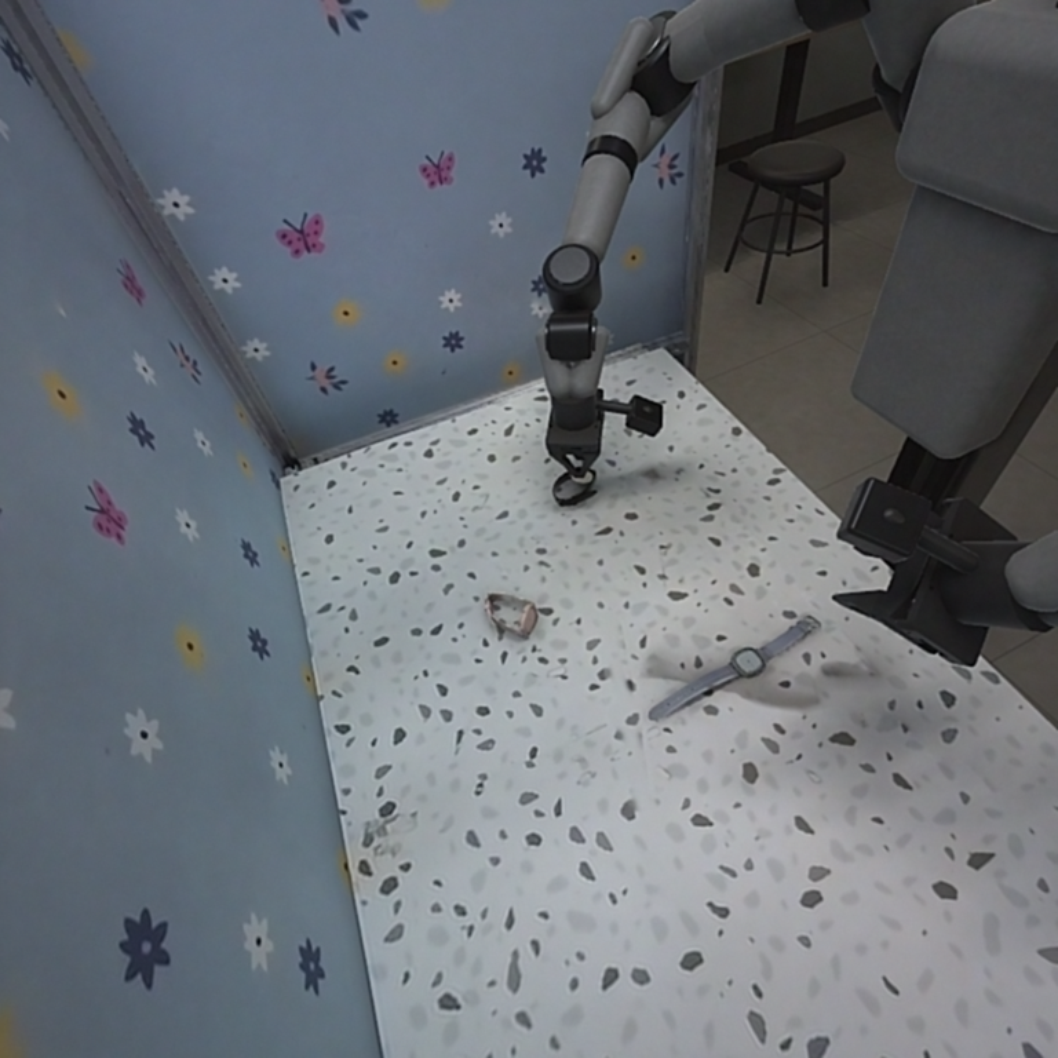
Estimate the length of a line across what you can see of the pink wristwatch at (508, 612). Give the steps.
Physical span ≈ 6.6 cm
Edge pixels: (485, 605), (536, 622)
Apparent span = √((536 - 485)² + (622 - 605)²) = 54 px
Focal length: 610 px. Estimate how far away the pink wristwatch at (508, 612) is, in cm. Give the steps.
Depth = focal length × physical span / apparent span = 610 × 6.6 / 54 = 74.6 cm
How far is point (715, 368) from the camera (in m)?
2.19
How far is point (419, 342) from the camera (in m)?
1.00
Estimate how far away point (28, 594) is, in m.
0.35
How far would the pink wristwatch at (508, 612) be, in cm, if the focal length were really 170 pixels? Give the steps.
Depth = focal length × physical span / apparent span = 170 × 6.6 / 54 = 20.8 cm
